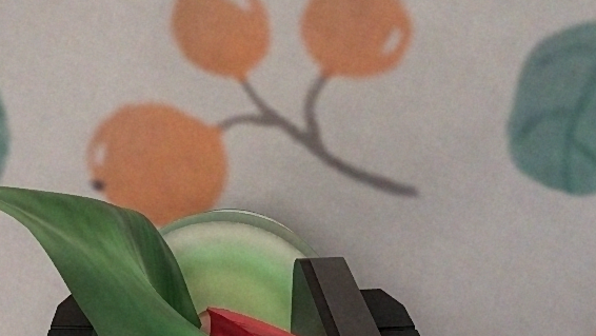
From the colourful streamer toy located at <212, 313>, how far is point <316, 245>?
3.2 inches
From where the camera is, is point <316, 245> the more distant one compared to the colourful streamer toy located at <212, 313>?
Yes
Depth estimate for point <162, 132>, please.
7.4 inches
